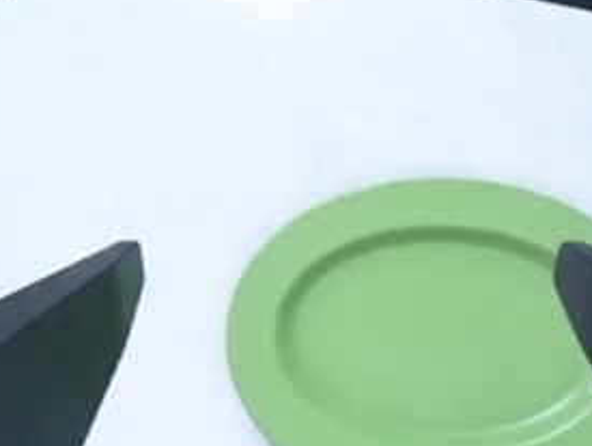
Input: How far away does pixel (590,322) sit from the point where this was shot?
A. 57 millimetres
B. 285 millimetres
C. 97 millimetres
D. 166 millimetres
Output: C
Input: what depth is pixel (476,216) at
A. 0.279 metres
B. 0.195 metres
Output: A
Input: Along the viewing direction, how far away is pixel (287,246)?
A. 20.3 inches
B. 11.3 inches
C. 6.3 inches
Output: B
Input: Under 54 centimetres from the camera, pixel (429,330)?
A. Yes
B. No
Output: A
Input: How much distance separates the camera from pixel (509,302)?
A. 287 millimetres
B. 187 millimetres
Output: A
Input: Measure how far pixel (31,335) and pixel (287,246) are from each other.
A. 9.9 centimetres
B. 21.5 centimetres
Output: B
